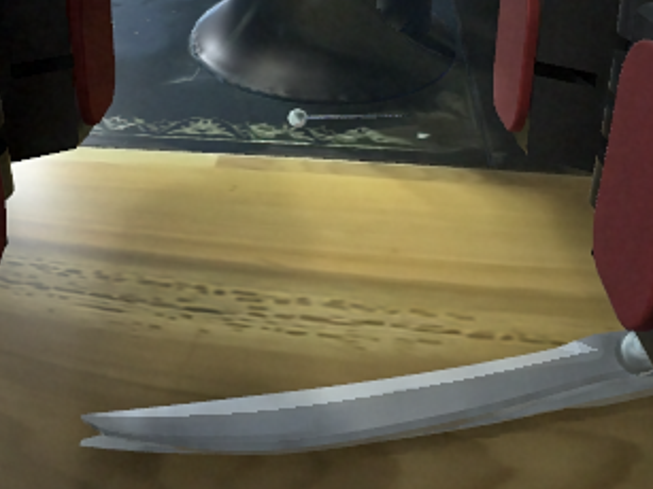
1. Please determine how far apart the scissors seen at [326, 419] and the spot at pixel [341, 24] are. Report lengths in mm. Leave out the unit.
149
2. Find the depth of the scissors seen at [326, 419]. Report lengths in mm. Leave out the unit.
137
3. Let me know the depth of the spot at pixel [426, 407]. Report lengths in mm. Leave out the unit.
138
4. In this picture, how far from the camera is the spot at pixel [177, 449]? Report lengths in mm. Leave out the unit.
136
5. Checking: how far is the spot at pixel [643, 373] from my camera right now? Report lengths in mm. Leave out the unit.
140
